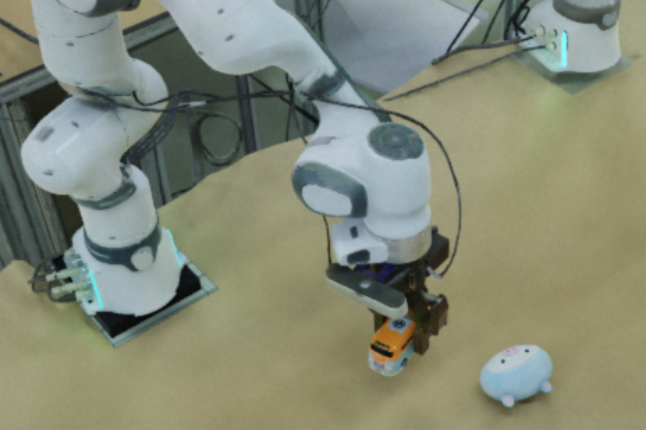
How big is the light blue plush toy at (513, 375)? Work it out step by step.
Real span ~ 10.8 cm
Edges: (481, 388), (551, 361)
Span in the image = sqrt((551 - 481)**2 + (388 - 361)**2) = 75 px
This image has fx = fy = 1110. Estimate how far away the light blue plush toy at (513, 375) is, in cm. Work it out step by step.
Depth = focal length * real span / span in the image = 1110 * 10.8 / 75 = 159.8 cm
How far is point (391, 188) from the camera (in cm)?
137.7
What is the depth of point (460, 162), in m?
2.04
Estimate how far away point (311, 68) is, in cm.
144.2
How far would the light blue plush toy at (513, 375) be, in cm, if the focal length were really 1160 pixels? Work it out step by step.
Depth = focal length * real span / span in the image = 1160 * 10.8 / 75 = 167.0 cm
